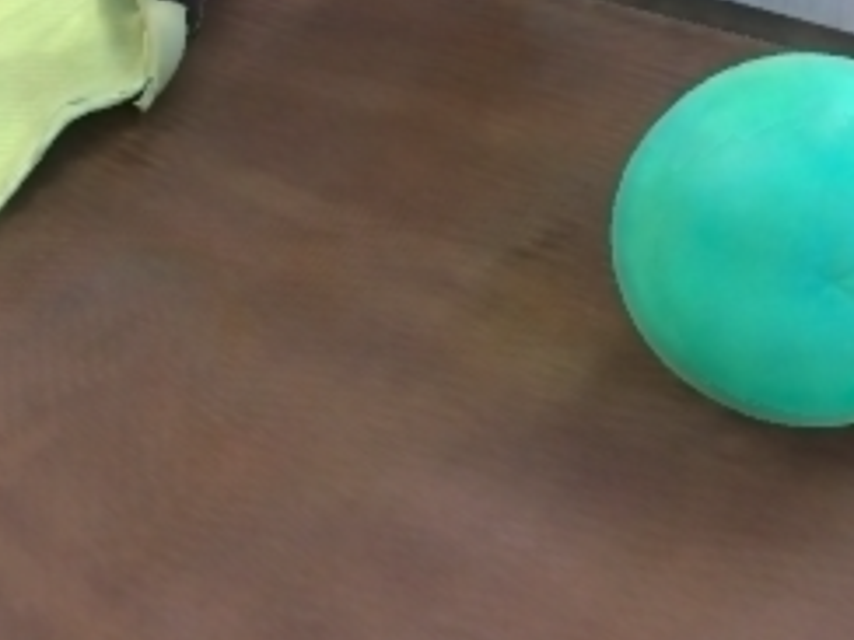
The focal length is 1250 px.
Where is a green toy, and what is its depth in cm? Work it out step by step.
Position in the image: (736, 271)
Edge pixels: (813, 53), (813, 425)
Size in the image = 425 − 53 = 372 px
Real size ≈ 3.8 cm
Distance = focal length × real size ÷ size in the image = 1250 × 3.8 ÷ 372 = 12.8 cm
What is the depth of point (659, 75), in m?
0.21
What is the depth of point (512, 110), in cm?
21.1
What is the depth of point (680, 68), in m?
0.21
